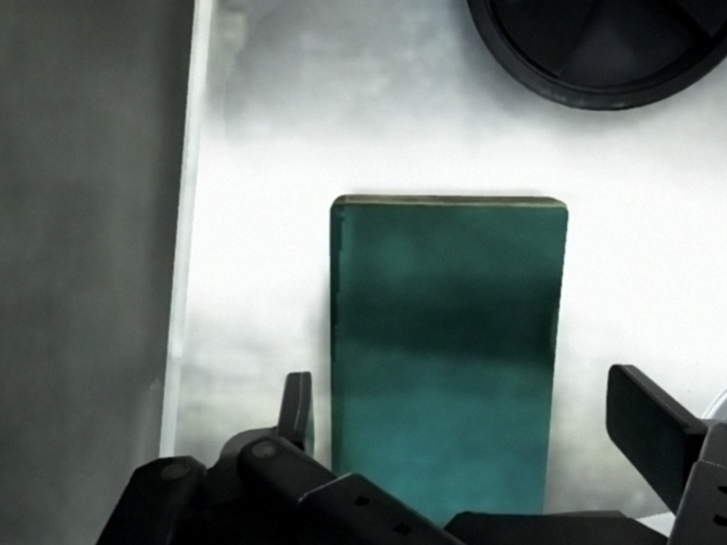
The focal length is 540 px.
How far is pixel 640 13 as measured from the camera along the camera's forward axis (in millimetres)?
162

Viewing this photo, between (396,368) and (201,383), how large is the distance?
0.07 meters

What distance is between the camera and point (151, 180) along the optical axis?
0.16 m

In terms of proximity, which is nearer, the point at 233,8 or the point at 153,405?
the point at 233,8

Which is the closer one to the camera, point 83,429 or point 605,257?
point 83,429

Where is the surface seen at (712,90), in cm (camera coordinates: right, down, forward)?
(11.2, -5.9, 17.1)

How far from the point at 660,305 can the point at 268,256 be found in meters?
0.14

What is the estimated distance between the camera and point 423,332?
0.571ft

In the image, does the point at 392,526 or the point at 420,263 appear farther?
the point at 420,263

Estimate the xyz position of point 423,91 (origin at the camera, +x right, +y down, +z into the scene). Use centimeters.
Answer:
(2.0, -5.9, 17.4)

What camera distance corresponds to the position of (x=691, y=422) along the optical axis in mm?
124

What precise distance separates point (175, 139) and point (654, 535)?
0.520 feet

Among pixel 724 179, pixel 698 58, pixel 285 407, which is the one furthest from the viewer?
pixel 724 179

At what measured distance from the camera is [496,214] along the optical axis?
0.538 feet

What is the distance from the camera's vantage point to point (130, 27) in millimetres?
130

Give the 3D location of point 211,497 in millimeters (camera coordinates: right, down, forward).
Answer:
(-30, 45, 107)

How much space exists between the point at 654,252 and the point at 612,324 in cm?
2.9

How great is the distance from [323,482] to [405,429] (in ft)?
0.28

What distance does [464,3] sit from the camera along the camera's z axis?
167 millimetres

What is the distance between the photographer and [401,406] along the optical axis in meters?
0.18

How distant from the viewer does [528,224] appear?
164 millimetres

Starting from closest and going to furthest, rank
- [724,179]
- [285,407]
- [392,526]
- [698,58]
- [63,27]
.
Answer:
[392,526] → [63,27] → [285,407] → [698,58] → [724,179]

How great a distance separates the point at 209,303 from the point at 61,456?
0.07 meters
